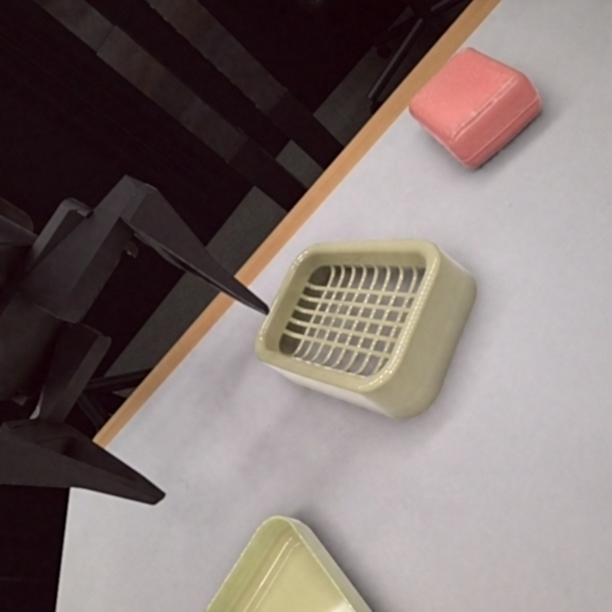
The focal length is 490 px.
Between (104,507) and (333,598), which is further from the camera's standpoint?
(104,507)

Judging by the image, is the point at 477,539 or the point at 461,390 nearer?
the point at 477,539

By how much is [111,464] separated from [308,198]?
0.306 metres

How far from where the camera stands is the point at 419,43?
1809mm

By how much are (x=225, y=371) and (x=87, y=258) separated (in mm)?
188

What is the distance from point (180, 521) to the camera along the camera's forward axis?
0.332 metres

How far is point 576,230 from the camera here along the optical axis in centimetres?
22.4

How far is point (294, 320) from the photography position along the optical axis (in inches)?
12.46

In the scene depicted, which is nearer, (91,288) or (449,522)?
(449,522)

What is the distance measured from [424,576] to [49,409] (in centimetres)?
19.5

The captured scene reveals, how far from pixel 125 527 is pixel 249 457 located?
0.473ft

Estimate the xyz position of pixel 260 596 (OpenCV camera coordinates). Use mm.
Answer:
(-24, 149, 249)

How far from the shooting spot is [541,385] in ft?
0.660

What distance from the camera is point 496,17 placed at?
0.352 metres

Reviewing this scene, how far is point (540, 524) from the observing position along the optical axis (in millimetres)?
177

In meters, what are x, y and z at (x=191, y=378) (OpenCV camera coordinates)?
(-0.099, 0.063, 0.418)

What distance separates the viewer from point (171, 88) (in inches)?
27.08
